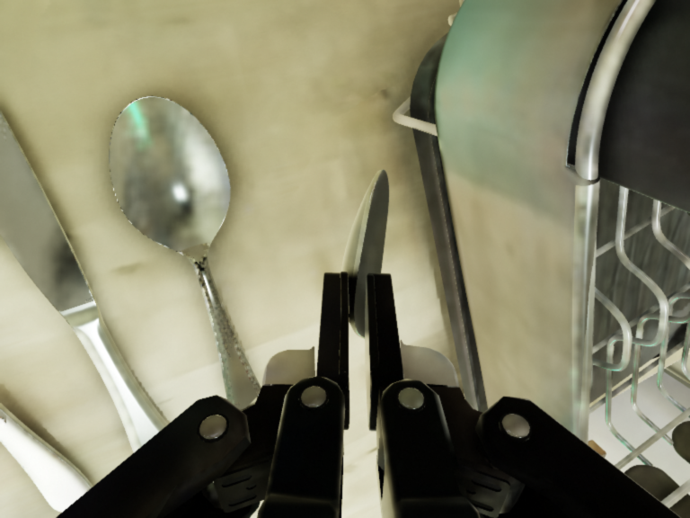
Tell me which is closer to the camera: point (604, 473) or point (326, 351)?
point (604, 473)

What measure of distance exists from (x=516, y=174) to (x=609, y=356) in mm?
254

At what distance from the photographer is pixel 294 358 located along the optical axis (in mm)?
100

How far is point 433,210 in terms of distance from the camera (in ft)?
0.737

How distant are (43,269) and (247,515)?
5.63 inches

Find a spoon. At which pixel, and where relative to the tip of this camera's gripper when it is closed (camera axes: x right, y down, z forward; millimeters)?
(176,179), offset (-74, -46, 55)

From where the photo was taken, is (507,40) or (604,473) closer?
(604,473)

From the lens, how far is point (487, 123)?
139 mm

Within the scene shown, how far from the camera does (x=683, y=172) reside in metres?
0.101

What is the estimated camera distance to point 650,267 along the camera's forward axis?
0.356 meters

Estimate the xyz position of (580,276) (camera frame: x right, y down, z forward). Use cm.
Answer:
(7.3, 0.5, 13.6)

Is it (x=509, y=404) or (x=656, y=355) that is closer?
(x=509, y=404)

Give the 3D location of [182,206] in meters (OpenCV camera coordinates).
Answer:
(-0.071, -0.023, 0.192)

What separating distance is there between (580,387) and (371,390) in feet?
0.373

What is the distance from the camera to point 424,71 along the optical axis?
185 mm

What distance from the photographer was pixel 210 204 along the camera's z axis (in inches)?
7.62

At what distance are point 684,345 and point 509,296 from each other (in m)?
0.303

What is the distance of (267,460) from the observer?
0.268ft
